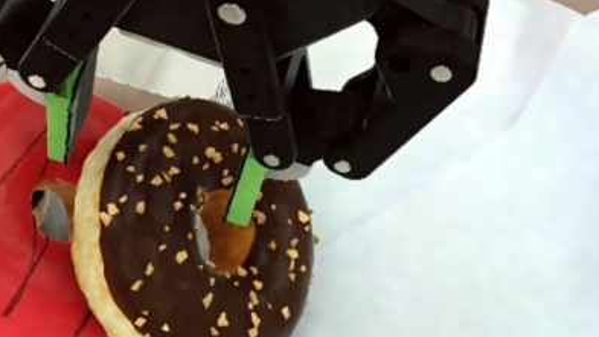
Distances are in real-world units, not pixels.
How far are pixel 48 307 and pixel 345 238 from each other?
13.5cm

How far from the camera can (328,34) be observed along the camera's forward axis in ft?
0.665

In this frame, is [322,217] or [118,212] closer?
[118,212]

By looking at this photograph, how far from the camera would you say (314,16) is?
0.198 metres

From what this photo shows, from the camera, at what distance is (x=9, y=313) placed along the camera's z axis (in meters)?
0.279

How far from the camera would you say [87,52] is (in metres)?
0.218

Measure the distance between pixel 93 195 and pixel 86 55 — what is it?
0.070 metres

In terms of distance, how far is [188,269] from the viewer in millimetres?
277

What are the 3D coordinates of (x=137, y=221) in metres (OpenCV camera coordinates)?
(-0.049, 0.016, 0.270)

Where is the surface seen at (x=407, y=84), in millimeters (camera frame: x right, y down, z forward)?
(25, -20, 207)

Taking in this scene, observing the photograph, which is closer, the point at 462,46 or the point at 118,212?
the point at 462,46

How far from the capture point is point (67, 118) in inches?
9.88

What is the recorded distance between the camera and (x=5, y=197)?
0.938ft

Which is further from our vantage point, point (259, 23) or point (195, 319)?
point (195, 319)

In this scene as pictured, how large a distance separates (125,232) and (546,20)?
0.262m

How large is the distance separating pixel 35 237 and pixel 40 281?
0.015 meters

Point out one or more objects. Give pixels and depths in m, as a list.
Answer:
- donut (169, 313): 0.272 m

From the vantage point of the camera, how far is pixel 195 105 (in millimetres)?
303
